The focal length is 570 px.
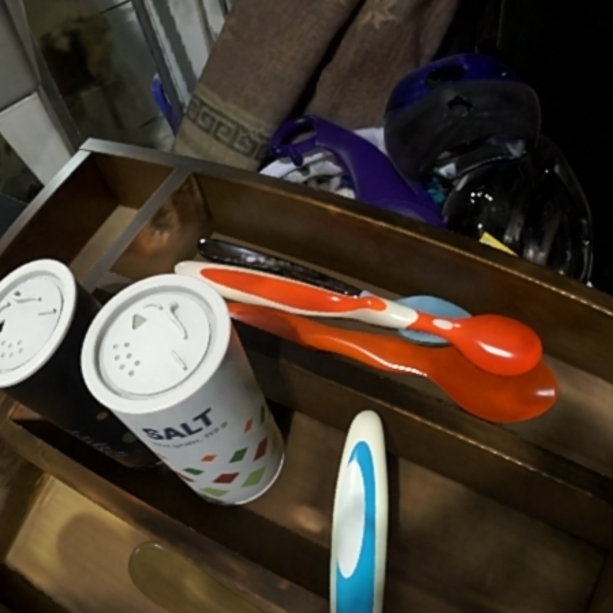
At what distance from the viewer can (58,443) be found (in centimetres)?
22.3

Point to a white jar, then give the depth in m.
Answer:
(190, 374), 0.140 m

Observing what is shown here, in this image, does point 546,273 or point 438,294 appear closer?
point 546,273

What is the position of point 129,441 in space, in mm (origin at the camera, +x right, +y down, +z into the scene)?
(-65, 46, 194)

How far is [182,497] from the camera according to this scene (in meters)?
0.209

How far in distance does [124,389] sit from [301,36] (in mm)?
824

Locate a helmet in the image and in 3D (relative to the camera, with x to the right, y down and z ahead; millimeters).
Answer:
(445,112), at (151, -229, 621)

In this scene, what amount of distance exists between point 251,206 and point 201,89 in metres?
0.747

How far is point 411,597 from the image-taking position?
0.577 ft

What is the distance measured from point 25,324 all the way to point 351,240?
0.133 meters

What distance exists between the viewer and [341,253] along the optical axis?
24.7 cm

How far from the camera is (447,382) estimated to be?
0.708 feet

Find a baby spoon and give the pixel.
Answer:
(361, 486)

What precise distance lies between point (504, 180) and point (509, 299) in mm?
505

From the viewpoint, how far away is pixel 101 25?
1.054 metres

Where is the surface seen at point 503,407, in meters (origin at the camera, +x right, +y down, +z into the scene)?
(0.076, 0.038, 0.208)

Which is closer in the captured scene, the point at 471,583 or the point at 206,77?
the point at 471,583

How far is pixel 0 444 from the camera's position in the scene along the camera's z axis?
191mm

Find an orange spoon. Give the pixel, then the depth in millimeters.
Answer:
(501,352), 203 millimeters

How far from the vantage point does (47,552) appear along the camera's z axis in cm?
20.3

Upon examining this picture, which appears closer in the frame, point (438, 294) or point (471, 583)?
point (471, 583)
